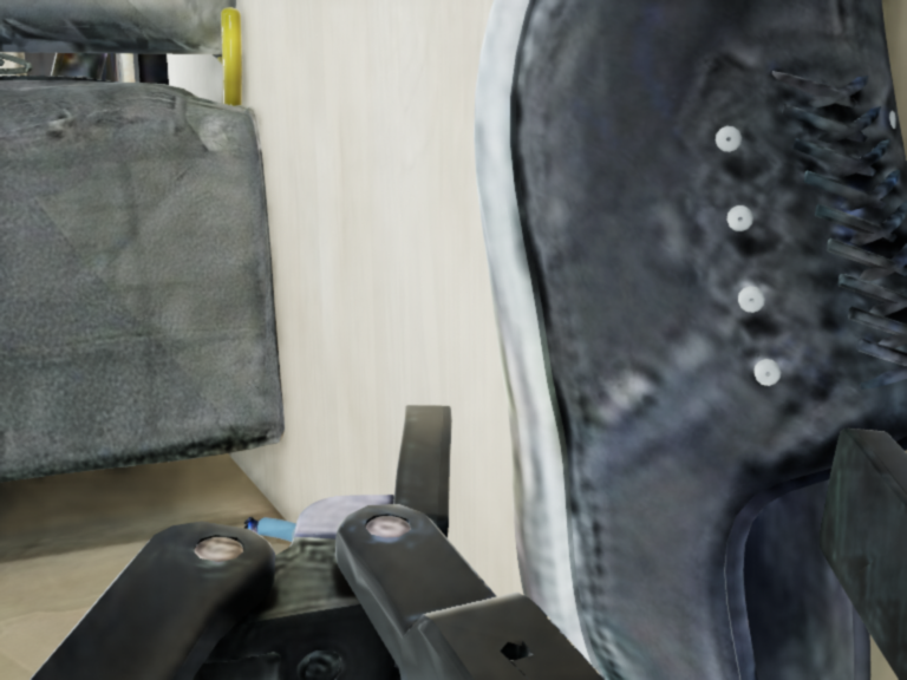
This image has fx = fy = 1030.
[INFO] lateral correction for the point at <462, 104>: left 0.026m
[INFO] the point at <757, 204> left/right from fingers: right 0.031m
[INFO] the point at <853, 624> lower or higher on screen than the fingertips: lower
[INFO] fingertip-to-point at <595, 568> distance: 0.087m
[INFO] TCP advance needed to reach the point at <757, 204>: 0.048m
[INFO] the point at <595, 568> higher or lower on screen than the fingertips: lower
